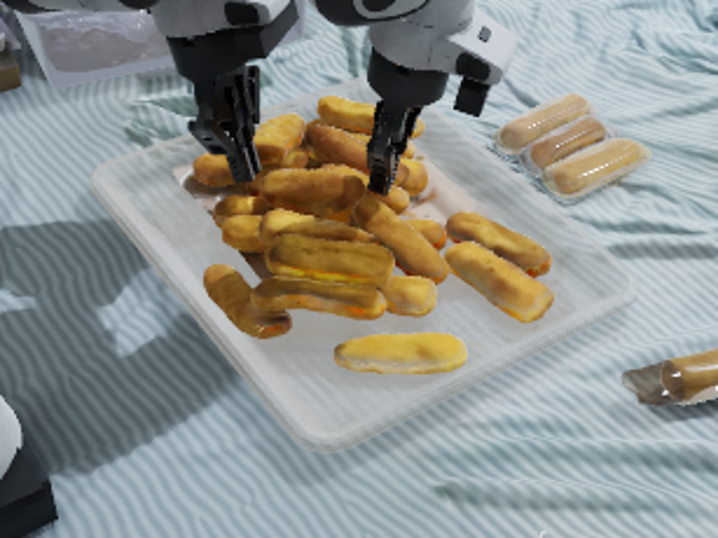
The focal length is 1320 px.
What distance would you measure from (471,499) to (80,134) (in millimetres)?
644

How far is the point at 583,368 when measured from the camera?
1.213 m

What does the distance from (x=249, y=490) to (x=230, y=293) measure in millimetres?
213

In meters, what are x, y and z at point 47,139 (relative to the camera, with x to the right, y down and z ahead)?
(-0.340, -0.143, 1.472)

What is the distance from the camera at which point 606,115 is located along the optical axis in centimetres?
149.8

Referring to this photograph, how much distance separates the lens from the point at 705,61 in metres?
1.572

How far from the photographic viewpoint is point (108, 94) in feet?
5.032

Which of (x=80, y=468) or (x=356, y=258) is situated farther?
(x=356, y=258)

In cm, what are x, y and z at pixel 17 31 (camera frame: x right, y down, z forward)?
(-41.6, -29.1, 163.7)

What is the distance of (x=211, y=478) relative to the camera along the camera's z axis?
112.1cm

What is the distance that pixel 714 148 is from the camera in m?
1.459

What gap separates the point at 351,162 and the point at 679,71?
0.461 meters

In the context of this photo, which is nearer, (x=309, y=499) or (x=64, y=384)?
(x=309, y=499)

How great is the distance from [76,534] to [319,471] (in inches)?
7.87

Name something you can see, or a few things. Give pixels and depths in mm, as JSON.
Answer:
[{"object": "wrapped elongated snack", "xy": [581, 127], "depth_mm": 1440}, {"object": "fried stick", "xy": [281, 185], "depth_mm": 1330}]

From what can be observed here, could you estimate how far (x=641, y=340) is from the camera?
1.236 meters

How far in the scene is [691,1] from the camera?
169.7 centimetres

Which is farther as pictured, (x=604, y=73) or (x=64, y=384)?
(x=604, y=73)
